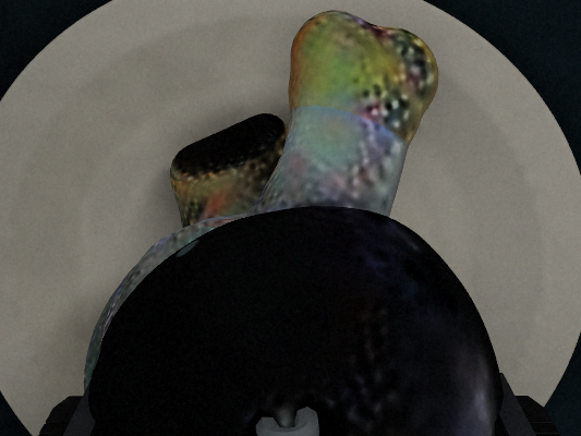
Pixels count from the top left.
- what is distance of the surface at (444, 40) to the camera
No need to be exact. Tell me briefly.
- Somewhere near 10 in.
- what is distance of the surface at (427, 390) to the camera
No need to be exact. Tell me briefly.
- Somewhere near 5 in.
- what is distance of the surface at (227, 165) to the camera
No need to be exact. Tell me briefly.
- Somewhere near 9 in.
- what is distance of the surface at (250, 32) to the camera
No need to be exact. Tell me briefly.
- Somewhere near 10 in.
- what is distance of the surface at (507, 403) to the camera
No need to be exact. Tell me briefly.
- Somewhere near 6 in.
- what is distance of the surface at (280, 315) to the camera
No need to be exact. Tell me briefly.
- Somewhere near 5 in.
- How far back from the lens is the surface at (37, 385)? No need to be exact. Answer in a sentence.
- Its depth is about 11 in.
